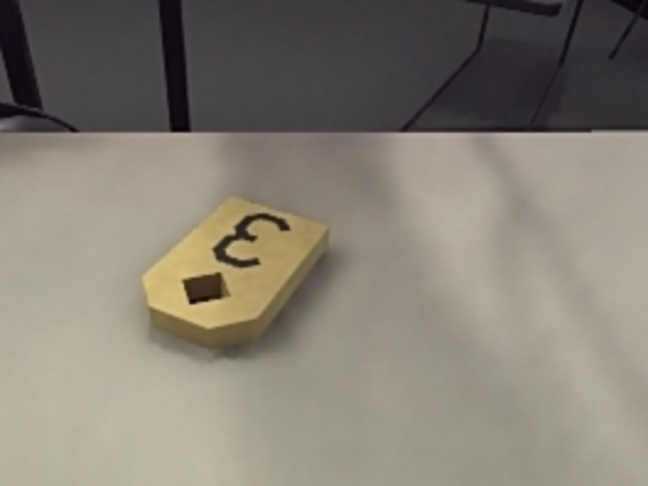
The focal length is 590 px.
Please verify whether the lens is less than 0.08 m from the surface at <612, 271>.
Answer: no
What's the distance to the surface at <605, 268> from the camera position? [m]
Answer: The camera is 0.195 m from the surface at <605, 268>.
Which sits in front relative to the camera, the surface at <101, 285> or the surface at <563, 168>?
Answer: The surface at <101, 285> is closer to the camera.
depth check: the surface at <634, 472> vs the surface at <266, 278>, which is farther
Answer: The surface at <266, 278>, I'd say.
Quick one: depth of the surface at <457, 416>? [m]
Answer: 0.142 m from the camera.
